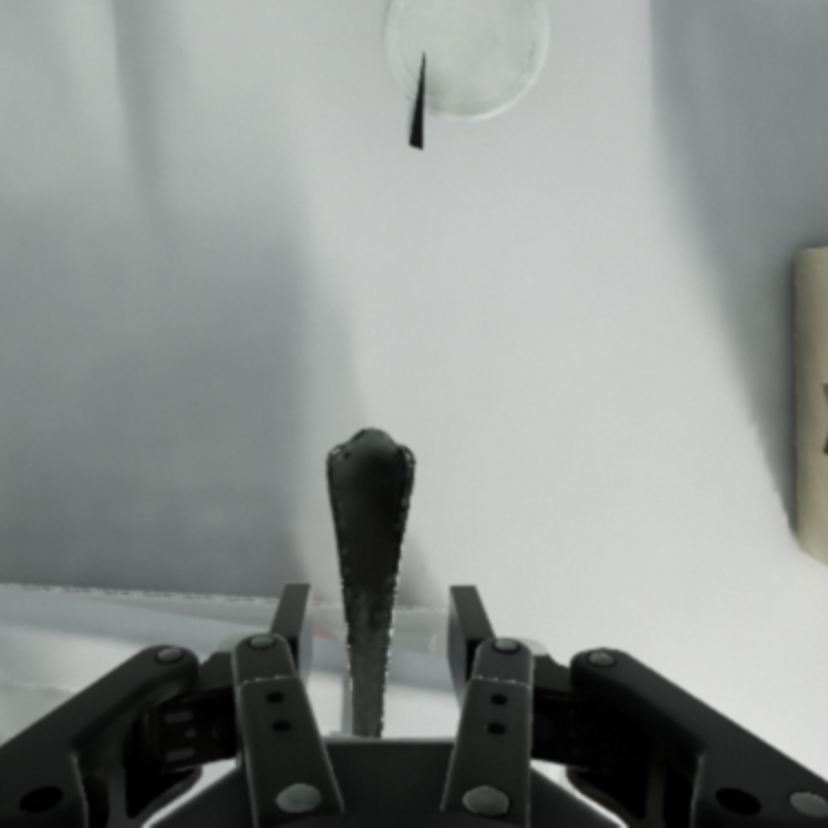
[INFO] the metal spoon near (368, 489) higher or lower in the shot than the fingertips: higher
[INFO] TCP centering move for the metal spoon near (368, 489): left 0.1 in, up 1.2 in
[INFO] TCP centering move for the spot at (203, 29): left 2.9 in, up 7.9 in
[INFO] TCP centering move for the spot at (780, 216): right 7.0 in, up 4.9 in
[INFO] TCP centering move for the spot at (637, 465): right 4.8 in, up 0.4 in
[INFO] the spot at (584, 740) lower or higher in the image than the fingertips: lower
